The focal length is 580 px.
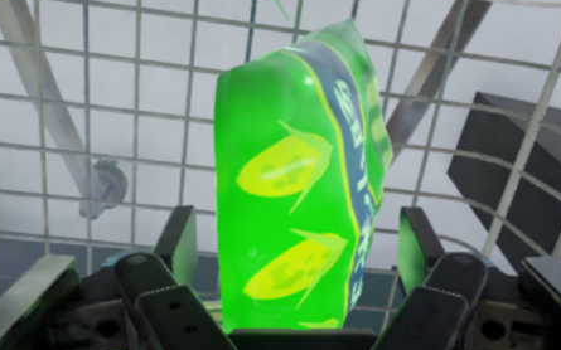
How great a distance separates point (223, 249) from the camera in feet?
0.449

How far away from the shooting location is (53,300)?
5.06 inches

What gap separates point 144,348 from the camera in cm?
12.0

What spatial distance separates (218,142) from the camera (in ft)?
0.419

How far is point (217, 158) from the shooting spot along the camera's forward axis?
0.127 metres

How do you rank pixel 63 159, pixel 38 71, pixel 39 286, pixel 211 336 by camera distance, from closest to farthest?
pixel 211 336 < pixel 39 286 < pixel 38 71 < pixel 63 159

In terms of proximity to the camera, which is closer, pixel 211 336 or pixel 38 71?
pixel 211 336

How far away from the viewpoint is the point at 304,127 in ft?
0.511

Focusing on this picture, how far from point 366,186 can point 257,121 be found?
0.068 m

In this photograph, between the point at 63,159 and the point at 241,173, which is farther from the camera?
the point at 63,159

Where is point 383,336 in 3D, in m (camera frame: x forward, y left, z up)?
(0.106, -0.019, -0.030)

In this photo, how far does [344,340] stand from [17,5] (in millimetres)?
362

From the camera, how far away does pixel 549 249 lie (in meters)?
0.487

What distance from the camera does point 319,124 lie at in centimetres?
16.2

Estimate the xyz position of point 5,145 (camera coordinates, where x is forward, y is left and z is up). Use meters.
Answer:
(0.308, 0.145, 0.016)

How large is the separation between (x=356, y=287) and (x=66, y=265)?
0.103 m

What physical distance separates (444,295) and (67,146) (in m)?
0.440
